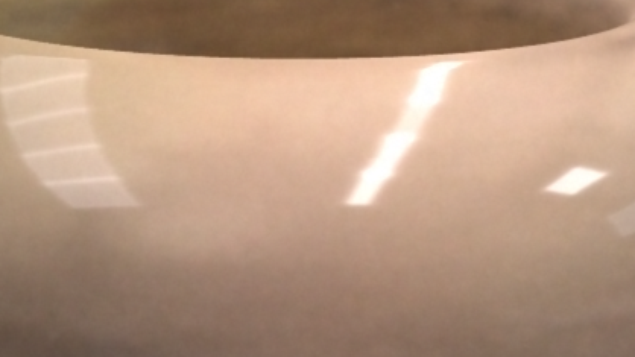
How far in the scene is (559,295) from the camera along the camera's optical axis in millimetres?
68

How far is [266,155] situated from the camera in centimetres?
6.6

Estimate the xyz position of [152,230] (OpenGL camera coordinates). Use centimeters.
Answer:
(-1.1, -0.3, -6.5)

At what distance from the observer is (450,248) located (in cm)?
6.5

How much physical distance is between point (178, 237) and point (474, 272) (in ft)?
0.07

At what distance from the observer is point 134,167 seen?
0.218 feet

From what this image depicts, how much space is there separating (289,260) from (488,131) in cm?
1.8

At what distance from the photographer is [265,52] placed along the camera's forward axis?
15.6 cm

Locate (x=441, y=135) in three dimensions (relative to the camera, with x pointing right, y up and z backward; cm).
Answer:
(0.9, 0.3, -6.8)

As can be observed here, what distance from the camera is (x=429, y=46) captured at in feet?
0.49

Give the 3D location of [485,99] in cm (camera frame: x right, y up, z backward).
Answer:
(1.2, 0.6, -7.1)

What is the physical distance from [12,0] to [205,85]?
0.201 ft

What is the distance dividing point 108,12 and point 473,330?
8.9cm

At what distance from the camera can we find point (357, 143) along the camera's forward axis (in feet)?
0.22

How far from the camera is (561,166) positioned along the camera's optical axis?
2.75 inches

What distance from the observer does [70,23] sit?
135mm
